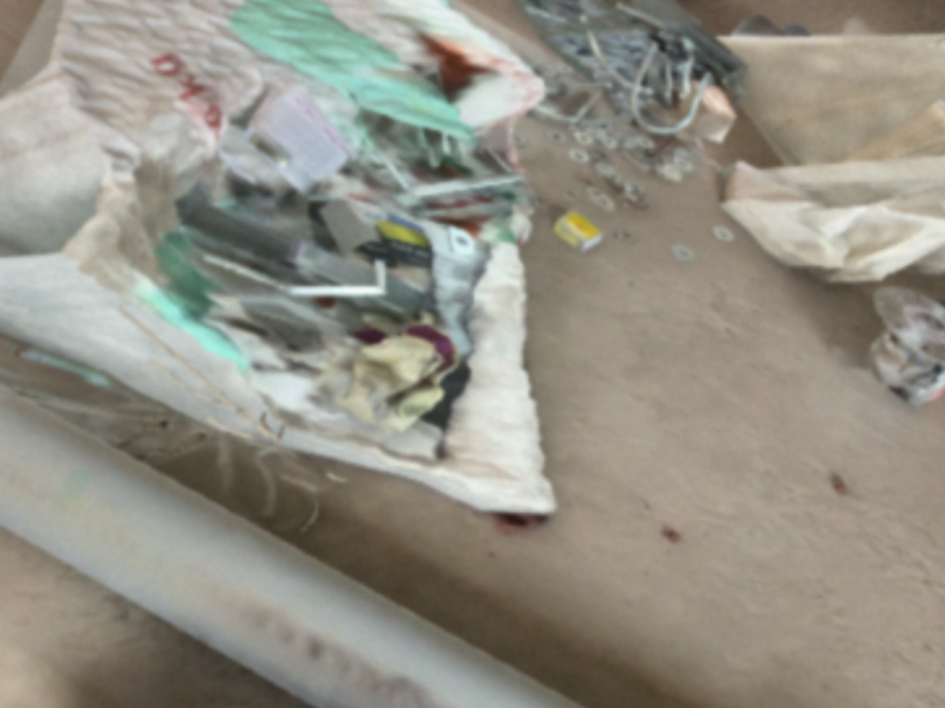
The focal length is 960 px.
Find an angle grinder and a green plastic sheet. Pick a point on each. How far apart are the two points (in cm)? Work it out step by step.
Angle grinder: pixel (935, 352), depth ≈ 87.5 cm
Green plastic sheet: pixel (321, 35), depth ≈ 97.3 cm
Offset in the image plane ≈ 65.3 cm
Depth offset = 97.3 - 87.5 = 9.8 cm
Total distance = √(offset in the image plane² + depth offset²) = √(65.3² + 9.8²) = 66.0 cm
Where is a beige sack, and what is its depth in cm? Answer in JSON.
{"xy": [842, 144], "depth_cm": 123.2}
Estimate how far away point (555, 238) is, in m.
1.028
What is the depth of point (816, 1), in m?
1.778
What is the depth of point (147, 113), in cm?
80.4
